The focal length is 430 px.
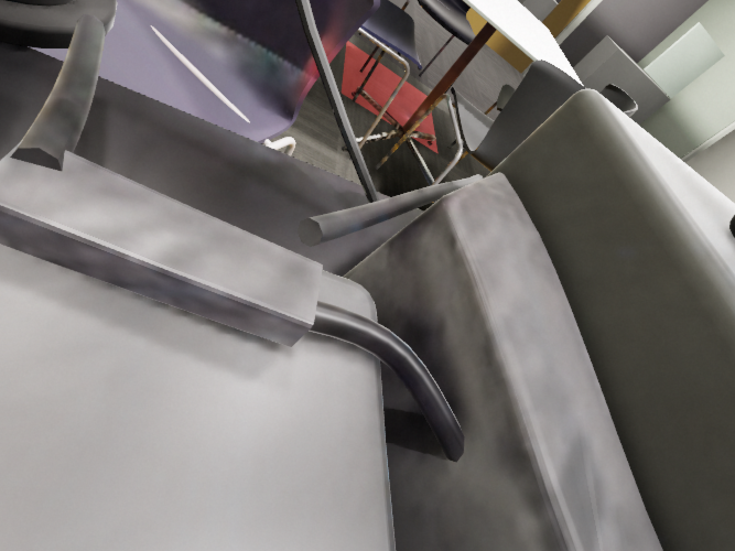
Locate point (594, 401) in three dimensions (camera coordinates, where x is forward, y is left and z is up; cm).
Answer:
(9.1, -4.9, -2.7)

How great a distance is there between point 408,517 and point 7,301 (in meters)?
0.081

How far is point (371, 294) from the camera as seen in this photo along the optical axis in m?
0.119

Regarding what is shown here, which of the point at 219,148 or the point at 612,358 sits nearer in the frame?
the point at 612,358

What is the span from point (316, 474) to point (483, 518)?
0.037 metres

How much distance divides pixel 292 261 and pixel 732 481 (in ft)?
0.277

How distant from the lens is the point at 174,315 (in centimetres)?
6.5

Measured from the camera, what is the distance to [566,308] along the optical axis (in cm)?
10.4

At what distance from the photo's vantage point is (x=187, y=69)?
806mm

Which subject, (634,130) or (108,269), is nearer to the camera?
(108,269)

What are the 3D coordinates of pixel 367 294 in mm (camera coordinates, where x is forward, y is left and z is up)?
(93, 0, -4)

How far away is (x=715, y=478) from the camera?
7.4 centimetres

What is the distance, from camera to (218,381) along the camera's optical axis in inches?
2.51

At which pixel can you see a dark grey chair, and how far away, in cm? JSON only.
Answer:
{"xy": [512, 119], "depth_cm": 123.7}

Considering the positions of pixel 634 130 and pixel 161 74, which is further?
pixel 161 74

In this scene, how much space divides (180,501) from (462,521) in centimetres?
5.5

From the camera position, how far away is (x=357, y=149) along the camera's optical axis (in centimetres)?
13.9

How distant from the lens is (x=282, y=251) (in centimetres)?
7.0
